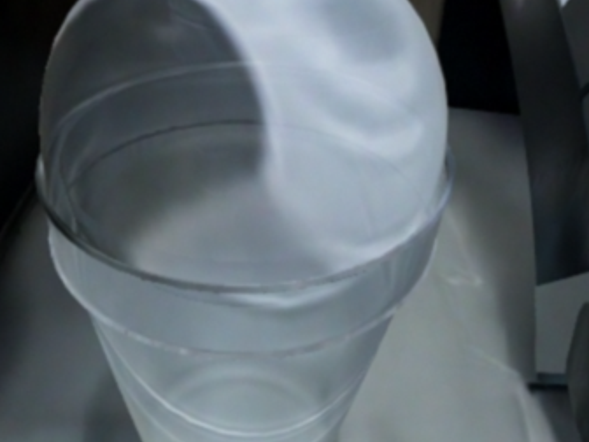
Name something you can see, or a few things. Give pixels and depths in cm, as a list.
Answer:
- clear shaker [260, 377]: 11.2 cm

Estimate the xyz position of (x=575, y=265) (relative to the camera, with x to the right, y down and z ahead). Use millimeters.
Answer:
(111, 18, 201)

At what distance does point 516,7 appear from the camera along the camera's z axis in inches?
9.88

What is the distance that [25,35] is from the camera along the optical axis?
26.8 centimetres

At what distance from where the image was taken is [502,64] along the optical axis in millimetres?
420

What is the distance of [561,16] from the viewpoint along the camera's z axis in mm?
208

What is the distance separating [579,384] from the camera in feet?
0.263

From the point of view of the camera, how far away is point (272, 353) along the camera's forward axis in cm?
10.1

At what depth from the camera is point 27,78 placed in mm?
276

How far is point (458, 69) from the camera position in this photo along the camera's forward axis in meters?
0.425
